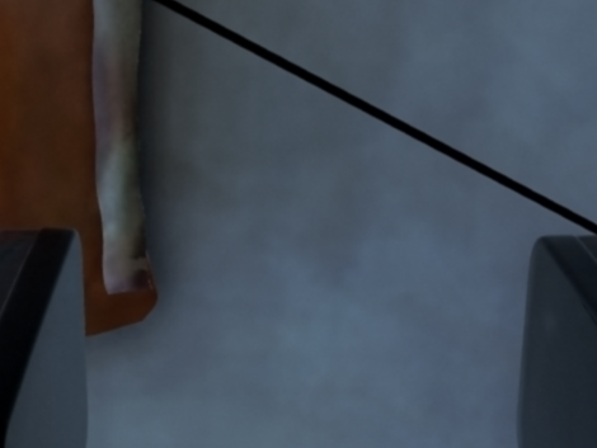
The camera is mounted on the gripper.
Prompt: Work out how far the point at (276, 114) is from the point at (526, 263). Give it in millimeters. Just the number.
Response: 40

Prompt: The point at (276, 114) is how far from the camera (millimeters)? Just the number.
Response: 152

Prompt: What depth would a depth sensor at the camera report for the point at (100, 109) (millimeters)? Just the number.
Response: 142

